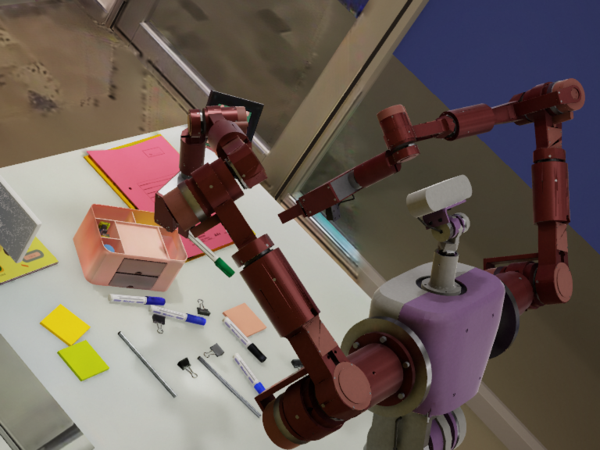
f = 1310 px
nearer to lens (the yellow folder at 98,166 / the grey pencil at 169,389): grey pencil
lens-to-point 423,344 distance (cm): 221
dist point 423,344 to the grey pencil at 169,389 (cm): 59
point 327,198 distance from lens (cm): 254
